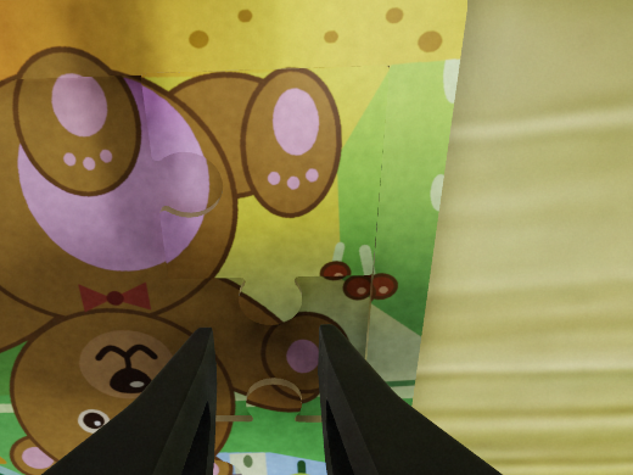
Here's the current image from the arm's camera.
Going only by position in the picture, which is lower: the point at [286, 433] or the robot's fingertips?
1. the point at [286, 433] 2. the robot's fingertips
1
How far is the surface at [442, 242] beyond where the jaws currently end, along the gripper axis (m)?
0.010 m
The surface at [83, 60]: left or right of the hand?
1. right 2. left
2
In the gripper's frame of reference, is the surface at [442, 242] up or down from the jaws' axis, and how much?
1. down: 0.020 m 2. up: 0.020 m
2
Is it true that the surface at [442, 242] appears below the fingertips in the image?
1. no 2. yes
1
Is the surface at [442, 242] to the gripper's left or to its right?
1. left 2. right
2
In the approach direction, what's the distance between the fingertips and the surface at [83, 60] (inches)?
0.2 in
